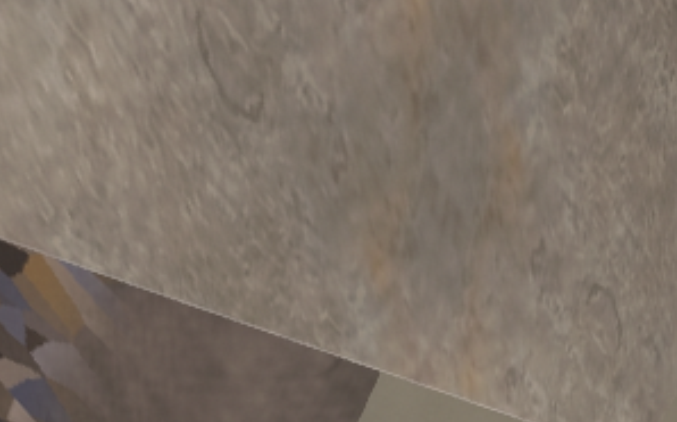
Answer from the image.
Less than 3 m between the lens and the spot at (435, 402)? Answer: yes
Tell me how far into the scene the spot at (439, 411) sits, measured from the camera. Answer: 1.81 m, roughly.
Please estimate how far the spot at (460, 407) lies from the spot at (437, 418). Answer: They're about 0.05 m apart.
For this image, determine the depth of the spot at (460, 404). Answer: Roughly 1.78 m from the viewpoint.
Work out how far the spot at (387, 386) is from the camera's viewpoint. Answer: Approximately 1.90 m.
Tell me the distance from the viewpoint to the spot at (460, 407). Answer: Somewhere near 1.78 m.
